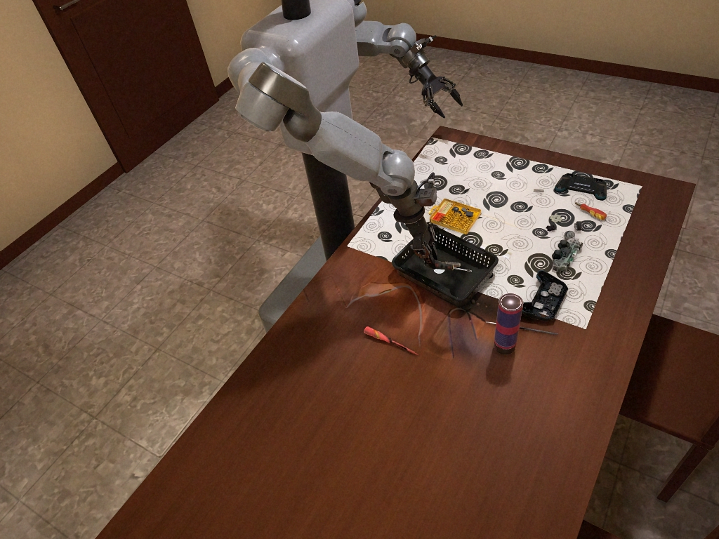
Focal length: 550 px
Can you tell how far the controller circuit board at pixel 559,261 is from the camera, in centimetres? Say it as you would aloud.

one hundred fifty-three centimetres

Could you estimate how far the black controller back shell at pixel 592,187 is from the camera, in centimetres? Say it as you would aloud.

one hundred seventy-three centimetres

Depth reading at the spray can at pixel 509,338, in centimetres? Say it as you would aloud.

one hundred thirty-two centimetres

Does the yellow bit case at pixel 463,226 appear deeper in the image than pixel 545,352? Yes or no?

yes

